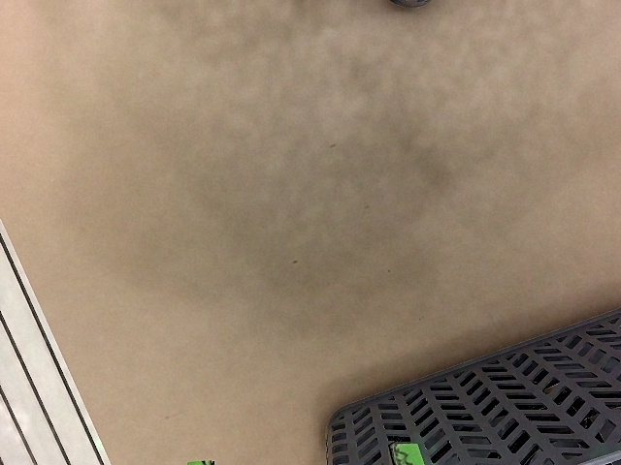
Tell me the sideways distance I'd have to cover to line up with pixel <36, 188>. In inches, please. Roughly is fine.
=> left: 6
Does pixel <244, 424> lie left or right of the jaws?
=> left
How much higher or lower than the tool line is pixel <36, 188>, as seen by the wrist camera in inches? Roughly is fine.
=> up: 3
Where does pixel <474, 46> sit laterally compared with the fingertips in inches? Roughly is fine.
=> right: 4
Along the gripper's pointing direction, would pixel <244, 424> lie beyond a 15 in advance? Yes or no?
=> no
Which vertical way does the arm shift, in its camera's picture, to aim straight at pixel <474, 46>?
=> up
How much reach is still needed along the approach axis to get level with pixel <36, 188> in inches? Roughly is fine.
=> 7
